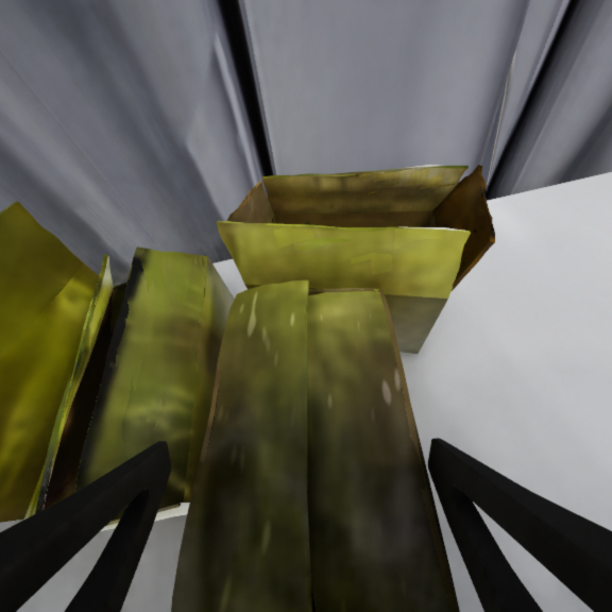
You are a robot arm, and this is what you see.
Find: distance between gripper tips and the surface at (505, 2). Answer in centimeters. Just the number.
=> 32.4
Fingers closer to the surface at (112, 78) or the surface at (515, 168)?
=> surface at (112, 78)
